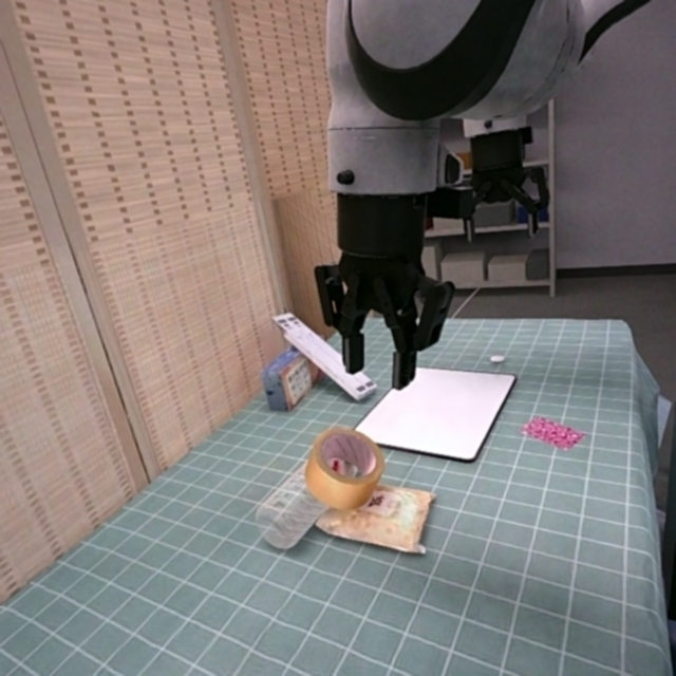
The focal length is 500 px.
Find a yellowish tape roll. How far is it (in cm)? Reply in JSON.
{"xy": [330, 489], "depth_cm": 62.5}
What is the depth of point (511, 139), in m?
0.722
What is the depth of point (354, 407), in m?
0.972
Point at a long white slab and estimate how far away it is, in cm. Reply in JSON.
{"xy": [357, 382], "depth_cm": 99.5}
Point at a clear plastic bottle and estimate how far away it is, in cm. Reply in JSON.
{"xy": [298, 503], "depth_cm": 63.5}
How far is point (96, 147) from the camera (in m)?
0.751
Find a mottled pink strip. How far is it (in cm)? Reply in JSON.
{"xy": [547, 432], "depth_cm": 79.4}
